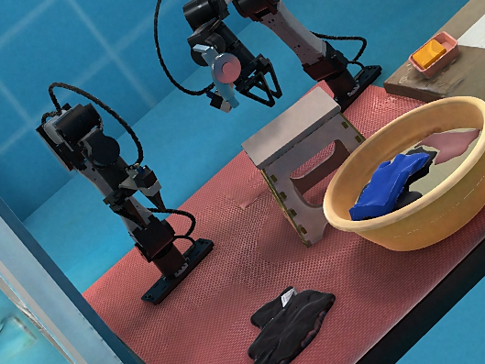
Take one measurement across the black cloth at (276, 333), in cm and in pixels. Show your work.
Real size ≈ 18.3 cm
Edges: (252, 358), (319, 291)
Size in the image = √((319 - 252)² + (358 - 291)²) = 95 px
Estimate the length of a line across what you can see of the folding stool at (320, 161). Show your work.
Real size ≈ 22.2 cm
Edges: (273, 197), (360, 132)
Size in the image = √((360 - 273)² + (197 - 132)²) = 109 px
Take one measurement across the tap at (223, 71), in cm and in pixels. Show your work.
Real size ≈ 5.1 cm
Edges: (211, 78), (239, 62)
Size in the image = √((239 - 211)² + (78 - 62)²) = 32 px
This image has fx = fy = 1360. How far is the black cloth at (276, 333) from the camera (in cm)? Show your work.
Distance from the camera = focal length × real size / size in the image = 1360 × 18.3 / 95 = 262.0 cm
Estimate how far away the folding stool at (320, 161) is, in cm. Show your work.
Distance from the camera = focal length × real size / size in the image = 1360 × 22.2 / 109 = 277.0 cm
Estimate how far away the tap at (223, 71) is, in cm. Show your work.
Distance from the camera = focal length × real size / size in the image = 1360 × 5.1 / 32 = 216.7 cm
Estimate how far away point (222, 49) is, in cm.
285.4
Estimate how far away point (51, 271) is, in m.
2.398
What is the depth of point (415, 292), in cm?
242.4
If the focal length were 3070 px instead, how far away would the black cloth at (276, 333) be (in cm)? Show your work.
Distance from the camera = focal length × real size / size in the image = 3070 × 18.3 / 95 = 591.4 cm
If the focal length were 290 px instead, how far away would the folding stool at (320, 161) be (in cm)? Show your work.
Distance from the camera = focal length × real size / size in the image = 290 × 22.2 / 109 = 59.1 cm
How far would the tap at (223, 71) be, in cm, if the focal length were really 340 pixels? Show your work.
Distance from the camera = focal length × real size / size in the image = 340 × 5.1 / 32 = 54.2 cm
